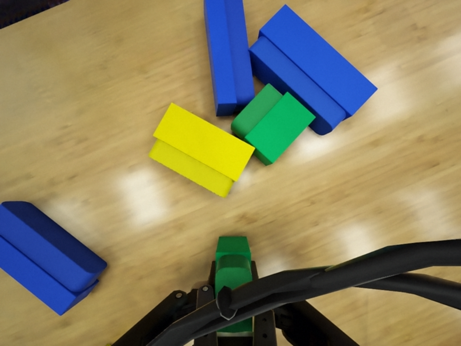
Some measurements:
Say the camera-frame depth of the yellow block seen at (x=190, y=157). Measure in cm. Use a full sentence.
The camera is separated from the yellow block seen at (x=190, y=157) by 15.6 centimeters.

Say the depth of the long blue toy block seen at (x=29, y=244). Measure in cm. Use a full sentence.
The camera is separated from the long blue toy block seen at (x=29, y=244) by 15.5 centimeters.

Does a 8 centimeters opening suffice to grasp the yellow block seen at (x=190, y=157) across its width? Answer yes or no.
Yes

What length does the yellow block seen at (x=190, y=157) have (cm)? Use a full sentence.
From one end to the other, the yellow block seen at (x=190, y=157) is roughly 9.4 centimeters.

